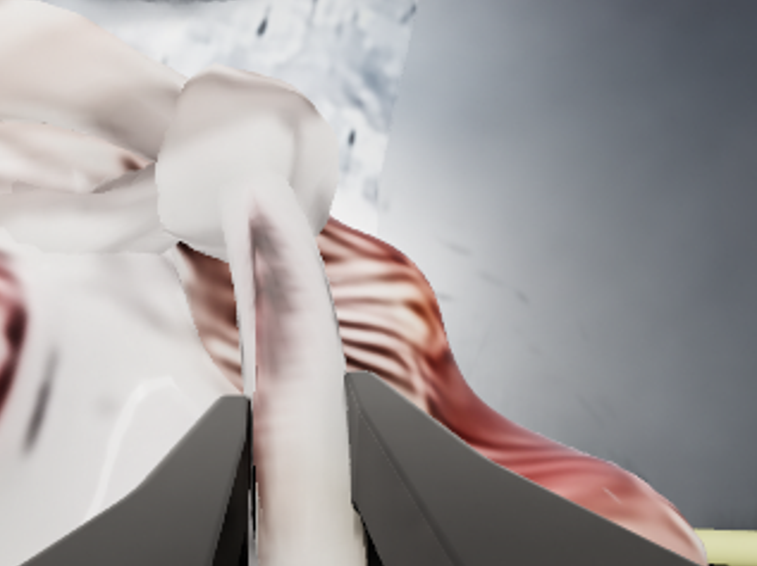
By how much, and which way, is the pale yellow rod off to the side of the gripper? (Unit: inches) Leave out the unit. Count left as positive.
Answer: -4.8
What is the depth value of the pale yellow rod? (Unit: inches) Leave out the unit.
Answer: 11.9
